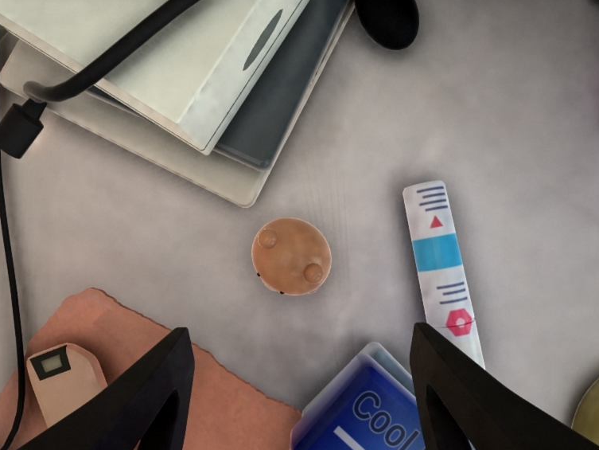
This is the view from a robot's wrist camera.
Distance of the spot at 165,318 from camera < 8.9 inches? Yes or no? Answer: yes
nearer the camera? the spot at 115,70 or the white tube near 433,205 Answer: the spot at 115,70
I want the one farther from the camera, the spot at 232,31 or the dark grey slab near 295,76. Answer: the dark grey slab near 295,76
